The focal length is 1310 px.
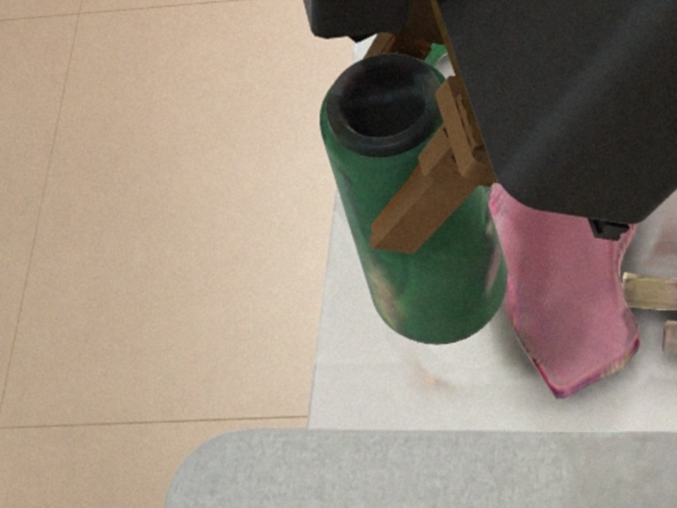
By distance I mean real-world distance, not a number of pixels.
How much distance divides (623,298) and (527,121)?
0.375 meters

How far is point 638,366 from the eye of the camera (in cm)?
63.8

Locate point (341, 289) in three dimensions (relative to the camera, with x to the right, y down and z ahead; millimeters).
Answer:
(2, 19, 697)

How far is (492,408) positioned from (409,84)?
31.3 cm

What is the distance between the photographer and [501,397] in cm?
64.6

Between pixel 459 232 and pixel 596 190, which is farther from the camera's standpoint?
pixel 459 232

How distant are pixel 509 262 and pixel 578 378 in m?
0.072

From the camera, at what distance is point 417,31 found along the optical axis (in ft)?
1.209

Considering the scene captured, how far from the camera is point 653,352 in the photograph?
640mm

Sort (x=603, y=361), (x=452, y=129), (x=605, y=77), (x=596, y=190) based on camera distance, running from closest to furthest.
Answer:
(x=605, y=77), (x=596, y=190), (x=452, y=129), (x=603, y=361)

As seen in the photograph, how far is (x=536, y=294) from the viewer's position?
0.642 metres

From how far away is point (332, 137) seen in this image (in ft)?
1.164

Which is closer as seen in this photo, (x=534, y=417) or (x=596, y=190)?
(x=596, y=190)

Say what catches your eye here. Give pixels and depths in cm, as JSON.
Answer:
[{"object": "short narrow yellowish bar", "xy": [639, 286], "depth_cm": 64.3}]

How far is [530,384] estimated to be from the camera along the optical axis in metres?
0.646

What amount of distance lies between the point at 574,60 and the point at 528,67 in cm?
1.6

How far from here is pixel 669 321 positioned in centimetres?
63.4

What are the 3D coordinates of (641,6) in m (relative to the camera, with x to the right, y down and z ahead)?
(0.058, -0.047, 0.248)
